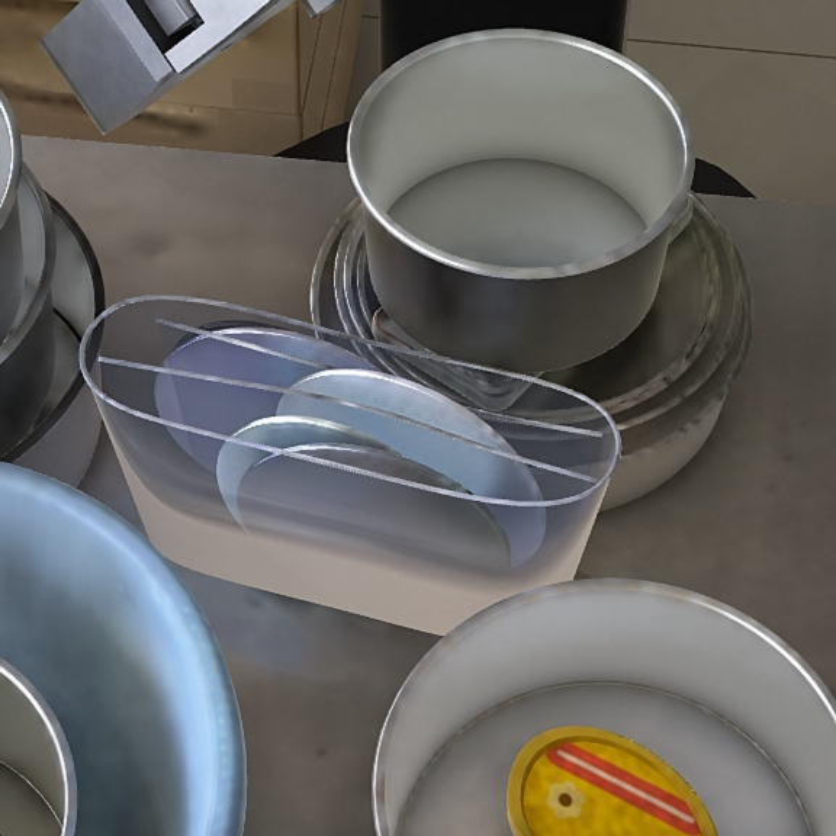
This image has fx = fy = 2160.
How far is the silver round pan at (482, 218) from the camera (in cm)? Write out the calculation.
Real span ≈ 14.4 cm
Edge pixels: (347, 160), (670, 232)
Apparent span = sqrt((670 - 347)^2 + (232 - 160)^2) = 331 px
Depth = focal length * real span / apparent span = 2160 * 14.4 / 331 = 94.0 cm
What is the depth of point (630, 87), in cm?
99.3
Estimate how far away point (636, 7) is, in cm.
223.9
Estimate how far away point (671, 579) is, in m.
0.991
